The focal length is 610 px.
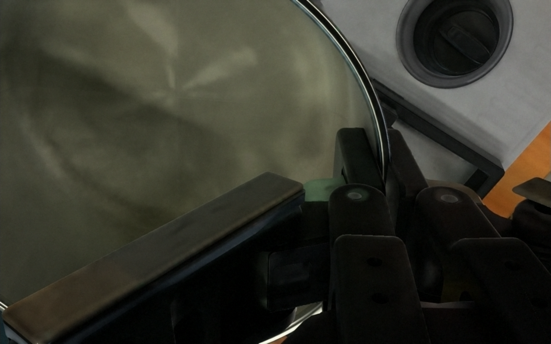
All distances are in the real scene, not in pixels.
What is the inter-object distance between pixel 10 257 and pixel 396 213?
11.6 cm

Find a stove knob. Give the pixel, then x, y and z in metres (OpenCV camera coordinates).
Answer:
(476,23), at (0.082, -0.060, 0.248)

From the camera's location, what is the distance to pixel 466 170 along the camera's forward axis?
0.295m

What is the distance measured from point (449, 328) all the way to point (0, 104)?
0.527ft

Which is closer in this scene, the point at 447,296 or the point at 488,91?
the point at 447,296

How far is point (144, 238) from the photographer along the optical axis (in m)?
0.100

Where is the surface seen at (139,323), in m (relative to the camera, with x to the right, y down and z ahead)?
(-0.019, 0.022, 0.087)

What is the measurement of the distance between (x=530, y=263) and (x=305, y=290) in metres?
0.044

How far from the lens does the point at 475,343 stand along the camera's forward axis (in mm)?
89

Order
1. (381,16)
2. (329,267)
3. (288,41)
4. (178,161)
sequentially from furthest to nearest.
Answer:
(381,16) → (178,161) → (288,41) → (329,267)

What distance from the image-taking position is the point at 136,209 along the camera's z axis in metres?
0.224

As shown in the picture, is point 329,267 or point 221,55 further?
point 221,55

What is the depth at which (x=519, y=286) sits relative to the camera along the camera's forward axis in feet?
0.300

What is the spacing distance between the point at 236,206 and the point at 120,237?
0.121 meters

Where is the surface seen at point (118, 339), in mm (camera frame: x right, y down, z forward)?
(-22, 23, 84)

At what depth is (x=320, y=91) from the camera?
0.200 metres

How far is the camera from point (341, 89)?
19.5 cm

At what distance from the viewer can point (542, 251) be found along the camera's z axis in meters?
0.117
